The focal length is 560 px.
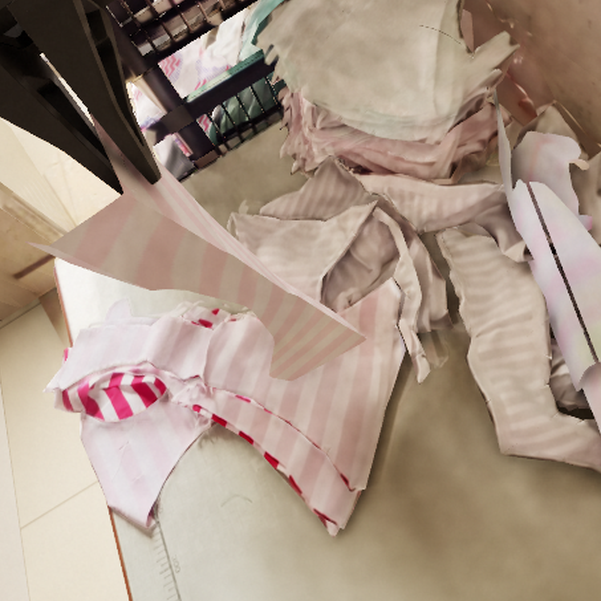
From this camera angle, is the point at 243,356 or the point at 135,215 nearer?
the point at 135,215

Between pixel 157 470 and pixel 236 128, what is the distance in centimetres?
38.8

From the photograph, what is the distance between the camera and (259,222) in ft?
1.88

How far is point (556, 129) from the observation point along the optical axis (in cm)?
48.1

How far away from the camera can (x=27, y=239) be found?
60.08 inches

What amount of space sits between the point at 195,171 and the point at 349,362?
33.7cm

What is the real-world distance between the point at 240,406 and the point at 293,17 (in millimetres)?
380

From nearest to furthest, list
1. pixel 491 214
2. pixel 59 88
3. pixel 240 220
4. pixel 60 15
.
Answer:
pixel 60 15
pixel 59 88
pixel 491 214
pixel 240 220

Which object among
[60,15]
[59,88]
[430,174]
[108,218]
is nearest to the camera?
[60,15]

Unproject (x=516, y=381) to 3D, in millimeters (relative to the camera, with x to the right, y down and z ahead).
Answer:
(160, 58, 420)

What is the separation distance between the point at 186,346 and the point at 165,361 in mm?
24

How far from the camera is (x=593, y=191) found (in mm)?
435

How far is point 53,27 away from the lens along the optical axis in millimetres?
182

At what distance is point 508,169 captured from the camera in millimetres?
448

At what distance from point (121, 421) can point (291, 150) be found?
31.9 centimetres

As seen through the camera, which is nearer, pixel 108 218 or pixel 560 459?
pixel 108 218

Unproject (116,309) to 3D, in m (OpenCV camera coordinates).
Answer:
(-0.202, 0.008, 0.615)

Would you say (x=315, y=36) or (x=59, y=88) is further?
(x=315, y=36)

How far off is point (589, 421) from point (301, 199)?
326mm

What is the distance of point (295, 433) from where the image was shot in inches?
19.21

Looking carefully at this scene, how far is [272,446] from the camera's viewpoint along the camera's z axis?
0.49 metres

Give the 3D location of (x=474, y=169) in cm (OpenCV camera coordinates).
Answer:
(16.8, -12.8, 52.8)

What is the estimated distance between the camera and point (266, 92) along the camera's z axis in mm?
663
